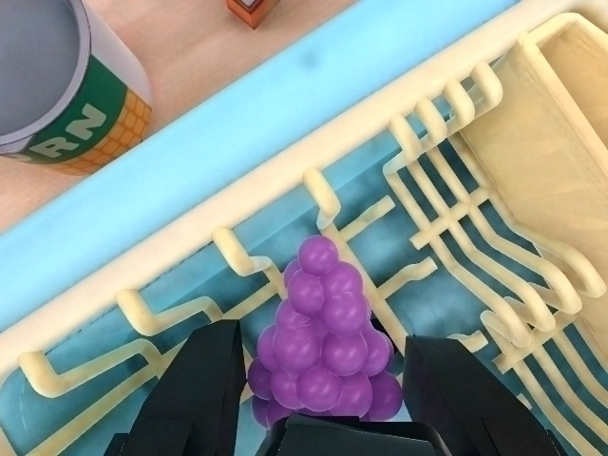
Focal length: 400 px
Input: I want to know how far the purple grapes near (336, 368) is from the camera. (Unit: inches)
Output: 4
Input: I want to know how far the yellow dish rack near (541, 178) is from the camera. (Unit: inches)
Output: 4
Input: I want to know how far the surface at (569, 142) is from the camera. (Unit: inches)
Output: 4
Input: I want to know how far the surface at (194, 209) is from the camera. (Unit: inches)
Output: 3
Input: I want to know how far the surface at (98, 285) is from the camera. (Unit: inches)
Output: 3
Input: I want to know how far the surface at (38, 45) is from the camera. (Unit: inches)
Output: 5
